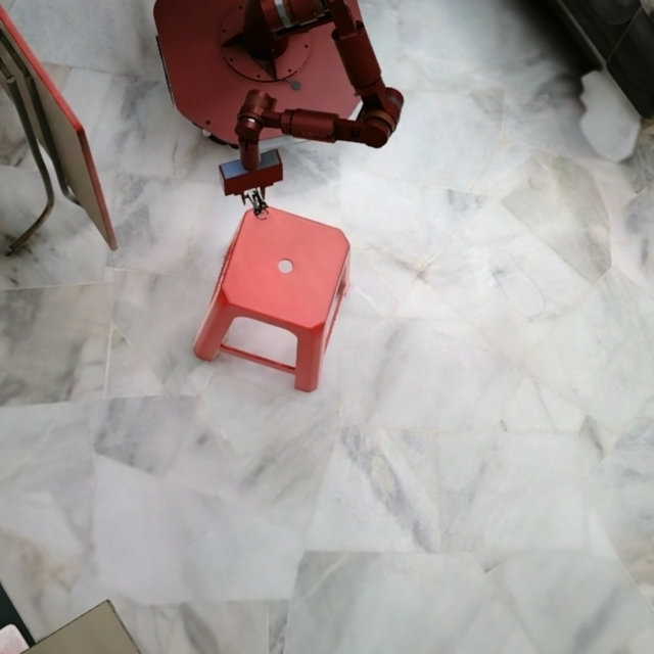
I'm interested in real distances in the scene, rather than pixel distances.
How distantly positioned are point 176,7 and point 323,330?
3.416 feet

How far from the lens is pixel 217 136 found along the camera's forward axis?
4.207m

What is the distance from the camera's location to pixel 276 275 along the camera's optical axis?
389.7cm

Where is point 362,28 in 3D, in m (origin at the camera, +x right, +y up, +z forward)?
(0.074, 0.626, 3.294)

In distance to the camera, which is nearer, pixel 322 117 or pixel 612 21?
pixel 322 117

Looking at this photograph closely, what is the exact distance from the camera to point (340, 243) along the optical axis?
12.921 ft

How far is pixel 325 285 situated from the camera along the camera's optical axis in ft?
12.806

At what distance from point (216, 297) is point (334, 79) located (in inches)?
30.23

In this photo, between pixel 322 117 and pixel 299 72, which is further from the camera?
pixel 299 72

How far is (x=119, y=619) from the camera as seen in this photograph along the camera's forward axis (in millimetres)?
3161

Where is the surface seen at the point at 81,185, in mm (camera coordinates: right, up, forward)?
(-592, 341, 3789)

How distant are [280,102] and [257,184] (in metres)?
0.671

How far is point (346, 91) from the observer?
168.52 inches

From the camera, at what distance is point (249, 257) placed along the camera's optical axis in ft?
12.803

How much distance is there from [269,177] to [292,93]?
0.696 meters

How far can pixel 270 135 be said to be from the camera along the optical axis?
422.0cm

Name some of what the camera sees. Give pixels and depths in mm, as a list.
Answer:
- folded table (22, 68): 3349 mm
- red plastic stool (254, 282): 3885 mm

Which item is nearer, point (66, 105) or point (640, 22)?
point (66, 105)
